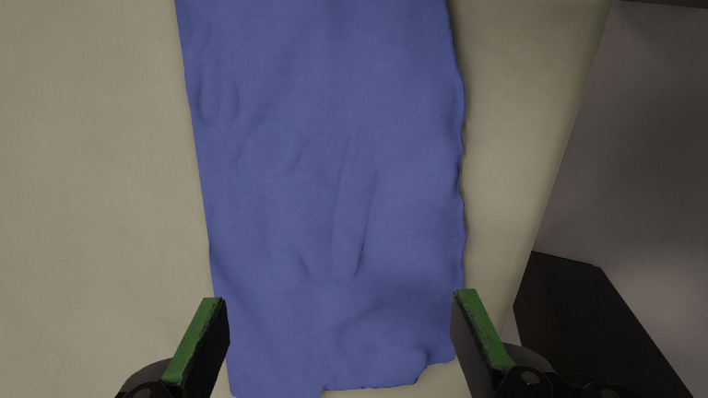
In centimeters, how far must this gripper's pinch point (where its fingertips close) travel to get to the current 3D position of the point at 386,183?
18.7

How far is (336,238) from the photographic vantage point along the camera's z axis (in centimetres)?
36.4

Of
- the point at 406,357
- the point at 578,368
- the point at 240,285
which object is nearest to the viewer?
the point at 406,357

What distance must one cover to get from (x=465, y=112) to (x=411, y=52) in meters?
0.062

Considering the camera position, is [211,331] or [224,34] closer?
[211,331]

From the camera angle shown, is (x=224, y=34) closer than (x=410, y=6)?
No

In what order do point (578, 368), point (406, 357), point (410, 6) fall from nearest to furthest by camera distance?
point (410, 6), point (406, 357), point (578, 368)

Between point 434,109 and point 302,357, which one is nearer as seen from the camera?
point 434,109

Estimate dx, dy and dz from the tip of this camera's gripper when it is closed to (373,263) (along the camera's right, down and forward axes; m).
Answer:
(0.025, 0.023, 0.205)

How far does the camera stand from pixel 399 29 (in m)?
0.288

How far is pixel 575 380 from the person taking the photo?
1.556 ft

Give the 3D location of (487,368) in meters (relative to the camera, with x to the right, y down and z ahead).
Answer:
(0.038, 0.049, 0.108)

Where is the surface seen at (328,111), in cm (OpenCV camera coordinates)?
(-2.2, -7.7, 32.6)

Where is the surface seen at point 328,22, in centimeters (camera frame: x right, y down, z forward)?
(-2.0, -14.1, 29.9)

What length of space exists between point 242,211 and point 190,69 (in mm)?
142

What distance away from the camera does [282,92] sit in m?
0.332

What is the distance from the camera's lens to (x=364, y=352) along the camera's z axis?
40.0 cm

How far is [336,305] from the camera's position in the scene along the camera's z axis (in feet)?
1.262

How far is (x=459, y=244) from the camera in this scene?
1.091ft

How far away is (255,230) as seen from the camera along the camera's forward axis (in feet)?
1.273

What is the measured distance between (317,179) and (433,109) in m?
0.123

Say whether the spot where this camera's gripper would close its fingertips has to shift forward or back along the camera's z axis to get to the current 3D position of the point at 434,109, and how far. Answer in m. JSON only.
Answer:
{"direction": "forward", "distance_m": 0.136}

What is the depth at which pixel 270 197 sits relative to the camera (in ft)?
1.219

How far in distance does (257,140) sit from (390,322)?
8.82 inches

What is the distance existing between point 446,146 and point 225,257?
10.39 inches

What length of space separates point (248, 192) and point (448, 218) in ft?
0.642

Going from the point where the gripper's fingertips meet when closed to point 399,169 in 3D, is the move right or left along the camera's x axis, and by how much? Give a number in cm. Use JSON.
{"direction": "right", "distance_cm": 4.6}
